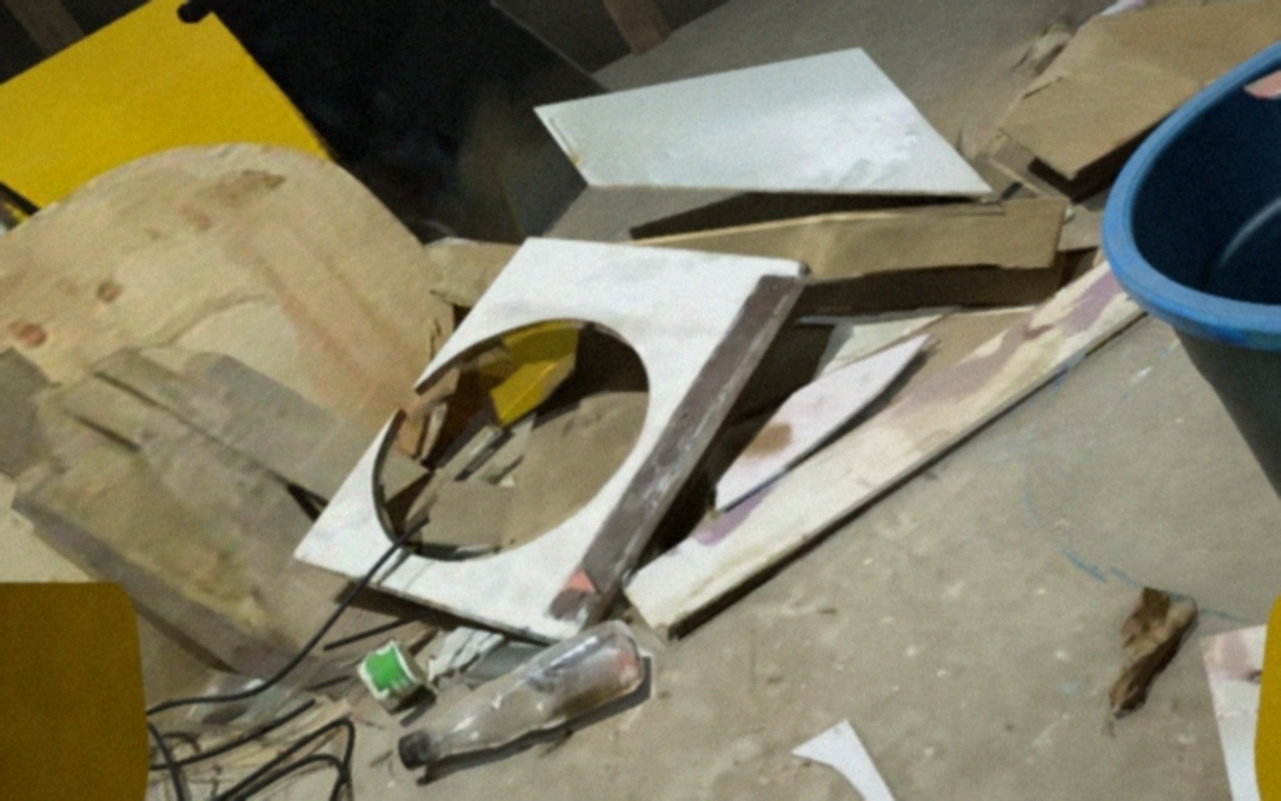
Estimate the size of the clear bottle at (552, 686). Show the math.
Actual size ~ 22.7 cm
Opposite edges: (400, 757), (638, 646)
Apparent size = sqrt((638 - 400)**2 + (757 - 646)**2) = 263 px
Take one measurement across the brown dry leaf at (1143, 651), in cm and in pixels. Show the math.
Actual size ~ 3.5 cm
Opposite edges: (1117, 638), (1167, 664)
Apparent size = sqrt((1167 - 1117)**2 + (664 - 638)**2) = 56 px
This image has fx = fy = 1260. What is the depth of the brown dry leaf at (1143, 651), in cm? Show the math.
Distance = focal length * actual size / apparent size = 1260 * 3.5 / 56 = 78.8 cm
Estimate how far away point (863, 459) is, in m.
1.087
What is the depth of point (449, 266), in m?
1.764
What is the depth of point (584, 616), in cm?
109.3
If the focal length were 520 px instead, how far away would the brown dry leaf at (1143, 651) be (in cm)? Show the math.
Distance = focal length * actual size / apparent size = 520 * 3.5 / 56 = 32.5 cm
